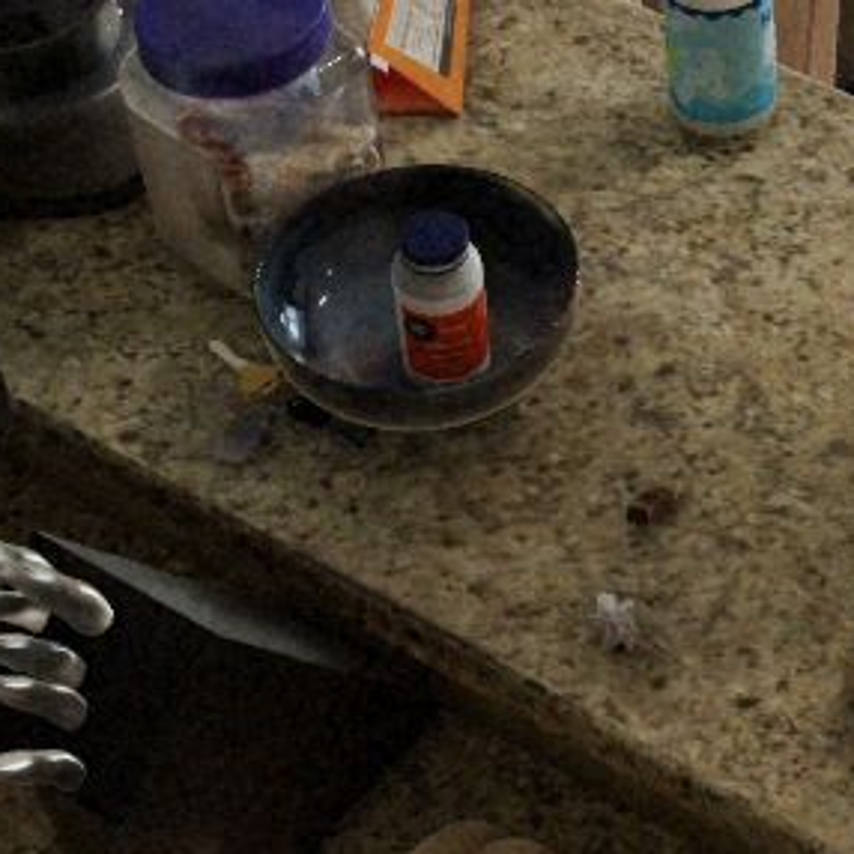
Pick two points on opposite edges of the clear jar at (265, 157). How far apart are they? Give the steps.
Actual size ≈ 14.5 cm
Edge pixels: (143, 179), (381, 138)
Apparent size = √((381 - 143)² + (179 - 138)²) = 242 px
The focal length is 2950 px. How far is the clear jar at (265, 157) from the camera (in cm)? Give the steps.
Distance = focal length · actual size / apparent size = 2950 · 14.5 / 242 = 176.8 cm
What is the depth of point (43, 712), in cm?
147.4
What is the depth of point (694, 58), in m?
1.81
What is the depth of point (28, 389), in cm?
174.9
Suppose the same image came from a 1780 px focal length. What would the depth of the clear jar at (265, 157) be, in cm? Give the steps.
Distance = focal length · actual size / apparent size = 1780 · 14.5 / 242 = 106.7 cm
